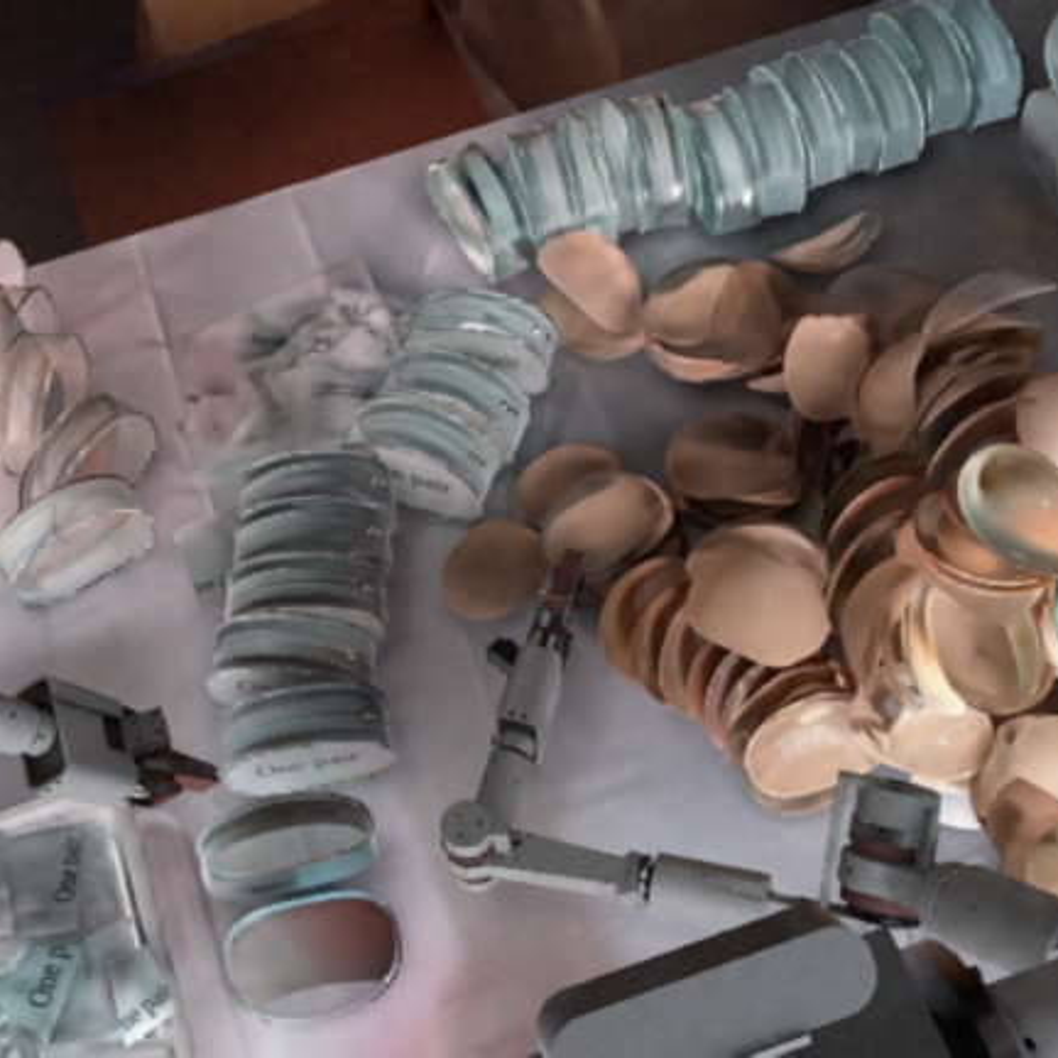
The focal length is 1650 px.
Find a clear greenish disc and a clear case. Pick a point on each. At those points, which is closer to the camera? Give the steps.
Clear greenish disc: pixel (814, 116), depth ~ 184.7 cm
Clear case: pixel (336, 946), depth ~ 153.9 cm
Comparison: 153.9 < 184.7
Closer: clear case
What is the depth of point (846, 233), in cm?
187.8
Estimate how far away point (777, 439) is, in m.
1.668
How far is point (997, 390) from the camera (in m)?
1.552
